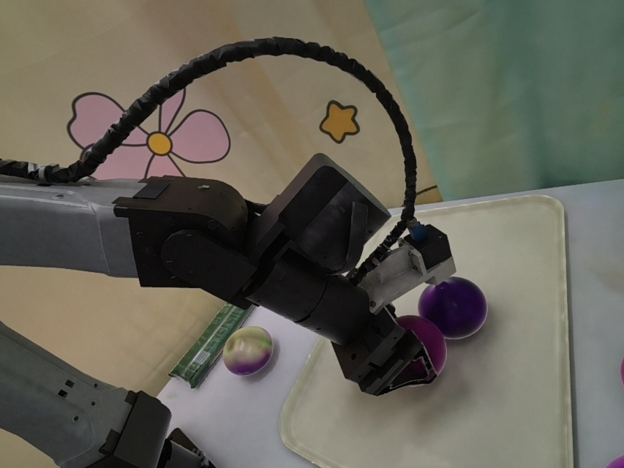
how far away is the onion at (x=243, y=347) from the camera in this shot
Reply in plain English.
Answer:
The picture puts the onion at (x=243, y=347) at a depth of 469mm.
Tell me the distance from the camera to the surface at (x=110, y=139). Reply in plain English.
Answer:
From the lens, the surface at (x=110, y=139) is about 194mm away.
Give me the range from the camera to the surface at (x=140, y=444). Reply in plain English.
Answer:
Seen from the camera, the surface at (x=140, y=444) lies at a depth of 317mm.
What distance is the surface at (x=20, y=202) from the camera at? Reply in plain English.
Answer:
Measured from the camera, the surface at (x=20, y=202) is 185mm away.
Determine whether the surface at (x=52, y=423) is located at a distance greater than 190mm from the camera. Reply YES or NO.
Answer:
YES
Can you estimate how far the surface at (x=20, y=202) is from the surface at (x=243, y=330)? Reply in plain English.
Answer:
The surface at (x=243, y=330) and the surface at (x=20, y=202) sit about 361mm from each other.
